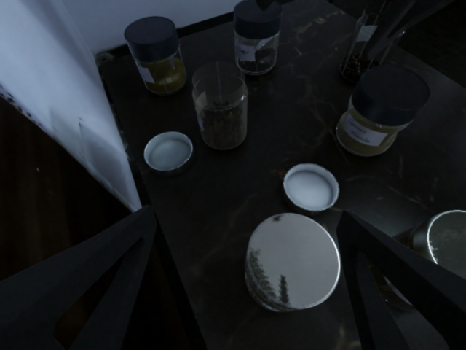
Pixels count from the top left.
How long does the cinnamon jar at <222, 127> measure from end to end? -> ~13.1 cm.
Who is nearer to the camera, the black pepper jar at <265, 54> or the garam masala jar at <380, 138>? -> The garam masala jar.
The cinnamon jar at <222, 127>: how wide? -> ~7.6 cm.
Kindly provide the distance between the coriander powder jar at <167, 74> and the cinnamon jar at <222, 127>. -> ~17.8 cm.
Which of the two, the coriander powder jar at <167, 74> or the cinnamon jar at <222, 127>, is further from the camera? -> The coriander powder jar.
